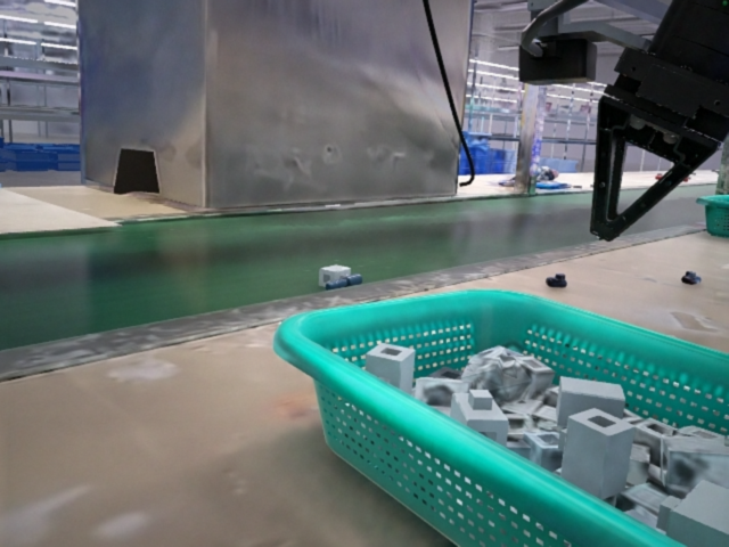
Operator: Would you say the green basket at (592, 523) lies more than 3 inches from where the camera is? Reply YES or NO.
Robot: YES
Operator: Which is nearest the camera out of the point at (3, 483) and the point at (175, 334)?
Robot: the point at (3, 483)
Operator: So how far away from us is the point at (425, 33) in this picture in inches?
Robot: about 47.6 inches
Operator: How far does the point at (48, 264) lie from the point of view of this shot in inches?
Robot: about 24.2 inches
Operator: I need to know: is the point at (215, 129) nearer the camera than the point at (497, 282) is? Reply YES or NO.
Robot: NO
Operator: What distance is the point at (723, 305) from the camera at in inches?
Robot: about 23.6 inches
